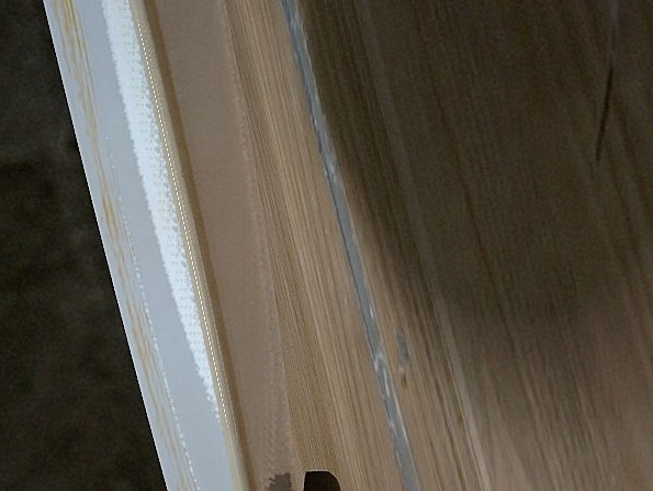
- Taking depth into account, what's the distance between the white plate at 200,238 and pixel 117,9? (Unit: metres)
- approximately 0.169m
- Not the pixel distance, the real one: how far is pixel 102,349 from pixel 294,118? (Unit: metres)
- approximately 0.268m
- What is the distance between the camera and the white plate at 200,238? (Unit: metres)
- approximately 0.066m
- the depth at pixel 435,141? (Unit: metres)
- approximately 0.270m
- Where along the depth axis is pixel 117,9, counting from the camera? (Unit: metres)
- approximately 0.220m
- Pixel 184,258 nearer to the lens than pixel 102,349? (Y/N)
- Y
